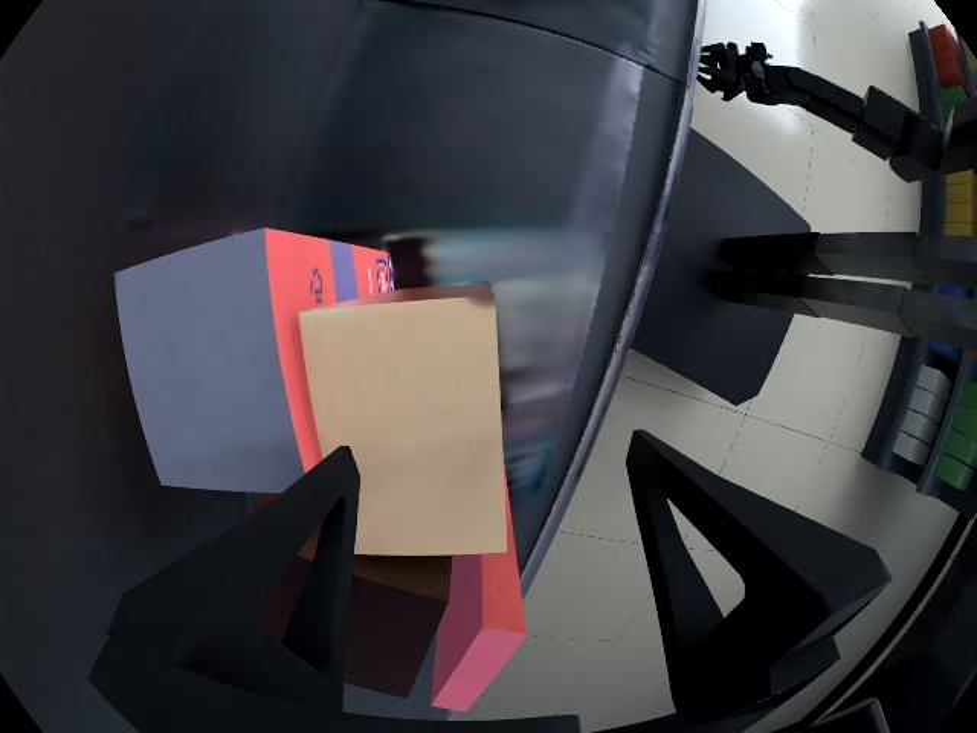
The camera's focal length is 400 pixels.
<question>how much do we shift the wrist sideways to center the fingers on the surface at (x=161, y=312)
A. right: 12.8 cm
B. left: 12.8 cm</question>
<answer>B. left: 12.8 cm</answer>
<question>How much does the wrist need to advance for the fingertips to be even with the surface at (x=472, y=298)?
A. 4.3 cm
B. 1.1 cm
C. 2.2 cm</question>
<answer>A. 4.3 cm</answer>
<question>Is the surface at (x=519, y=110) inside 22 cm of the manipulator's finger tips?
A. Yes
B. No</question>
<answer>B. No</answer>
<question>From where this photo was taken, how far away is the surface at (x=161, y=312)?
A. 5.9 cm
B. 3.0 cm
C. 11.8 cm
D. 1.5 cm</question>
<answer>C. 11.8 cm</answer>
